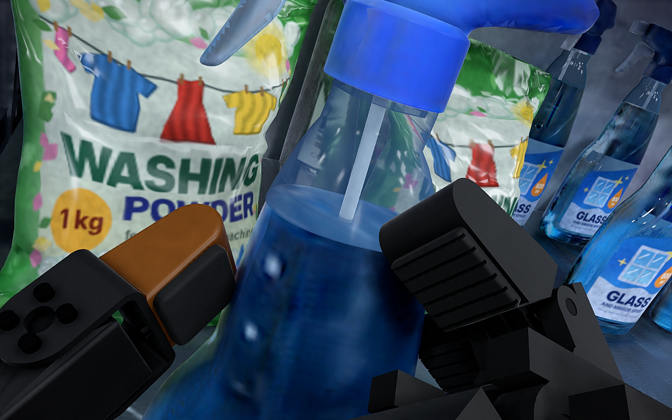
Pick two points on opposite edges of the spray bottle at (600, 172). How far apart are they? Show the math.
True size: about 22.2 cm
Edge pixels: (560, 241), (656, 80)
Apparent size = sqrt((656 - 560)^2 + (241 - 80)^2) = 187 px
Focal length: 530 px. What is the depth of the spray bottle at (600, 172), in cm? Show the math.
Depth = focal length * true size / apparent size = 530 * 22.2 / 187 = 62.9 cm
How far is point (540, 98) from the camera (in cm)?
44.5
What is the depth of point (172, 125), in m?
0.283
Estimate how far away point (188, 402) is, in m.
0.148
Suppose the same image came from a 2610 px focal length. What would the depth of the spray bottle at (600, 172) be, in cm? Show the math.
Depth = focal length * true size / apparent size = 2610 * 22.2 / 187 = 309.9 cm
